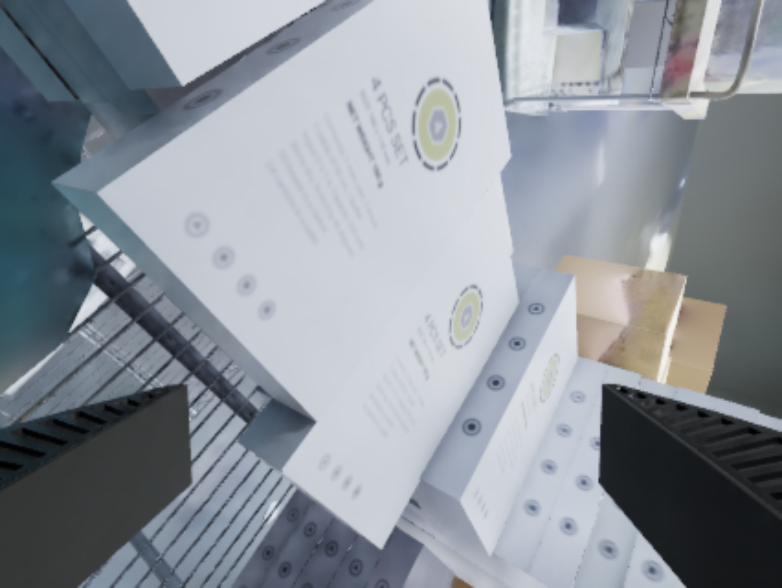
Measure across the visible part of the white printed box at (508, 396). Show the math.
Physical size ≈ 20.2 cm
Edges: (450, 527), (563, 273)
Size in the image = sqrt((563 - 450)^2 + (527 - 273)^2) = 278 px
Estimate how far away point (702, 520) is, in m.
0.074
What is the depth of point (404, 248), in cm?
19.9
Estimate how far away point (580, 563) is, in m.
0.308
